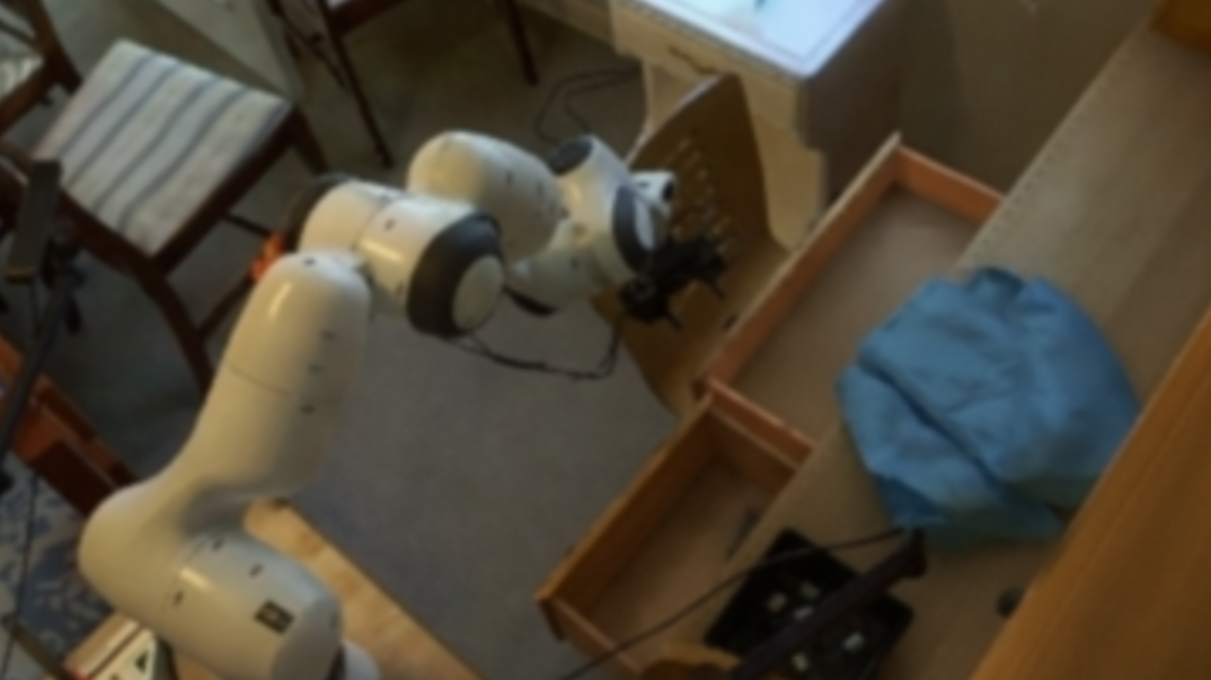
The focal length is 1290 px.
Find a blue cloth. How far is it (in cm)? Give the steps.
Pixel: (972, 383)
Edge pixels: (930, 280), (1051, 536)
Size in the image = sqrt((1051 - 930)^2 + (536 - 280)^2) = 283 px
Actual size ≈ 35.2 cm
Depth = focal length * actual size / size in the image = 1290 * 35.2 / 283 = 160.5 cm
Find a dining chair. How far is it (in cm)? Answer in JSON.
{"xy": [18, 72], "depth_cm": 270.8}
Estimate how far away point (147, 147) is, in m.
2.518
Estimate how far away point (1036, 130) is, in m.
2.363
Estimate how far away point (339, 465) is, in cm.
254.3
